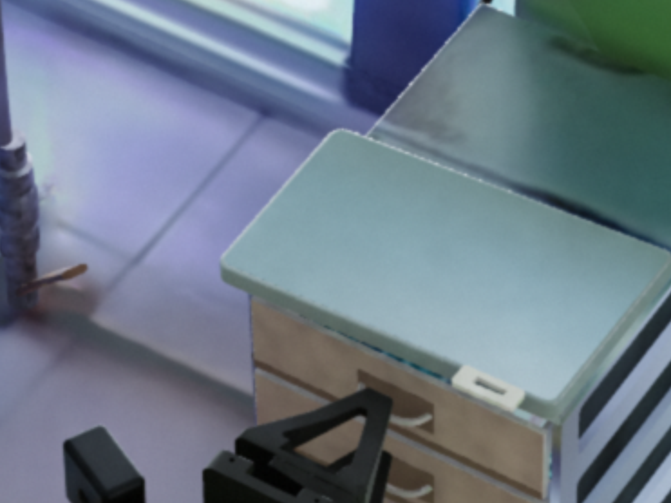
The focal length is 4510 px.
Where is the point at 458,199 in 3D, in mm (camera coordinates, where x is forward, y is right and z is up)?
(2138, 58, 24)

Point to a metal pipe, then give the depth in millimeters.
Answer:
[26,212], 2424 millimeters

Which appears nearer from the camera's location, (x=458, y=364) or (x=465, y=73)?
(x=458, y=364)

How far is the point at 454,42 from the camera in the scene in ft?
7.306

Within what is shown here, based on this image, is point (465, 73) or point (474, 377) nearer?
point (474, 377)

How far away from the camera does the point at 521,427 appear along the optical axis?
2.073 metres

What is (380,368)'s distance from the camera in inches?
82.88

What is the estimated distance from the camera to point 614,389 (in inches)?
83.75

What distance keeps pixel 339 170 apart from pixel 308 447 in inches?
5.42

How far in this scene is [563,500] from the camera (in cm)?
211.0

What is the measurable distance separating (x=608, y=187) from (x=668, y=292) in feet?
0.218

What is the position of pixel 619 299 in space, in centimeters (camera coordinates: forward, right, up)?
(209.3, 13.2, -2.2)

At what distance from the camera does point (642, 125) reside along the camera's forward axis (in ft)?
7.171

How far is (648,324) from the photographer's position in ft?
6.999

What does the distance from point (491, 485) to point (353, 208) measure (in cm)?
14.6

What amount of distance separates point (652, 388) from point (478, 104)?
16.2cm

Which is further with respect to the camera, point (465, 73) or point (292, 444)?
point (465, 73)

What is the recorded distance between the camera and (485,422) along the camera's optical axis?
2.087 m
